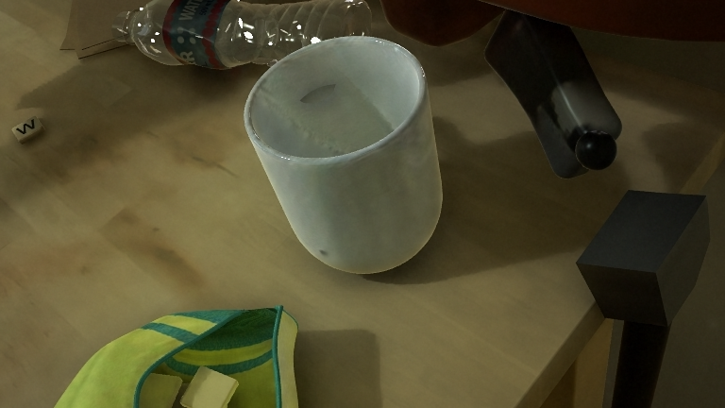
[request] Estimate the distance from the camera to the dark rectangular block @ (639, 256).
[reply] ~26.3 centimetres
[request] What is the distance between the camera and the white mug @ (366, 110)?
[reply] ~35.7 centimetres
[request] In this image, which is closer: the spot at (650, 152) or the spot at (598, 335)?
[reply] the spot at (650, 152)
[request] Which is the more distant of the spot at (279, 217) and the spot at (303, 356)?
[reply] the spot at (279, 217)
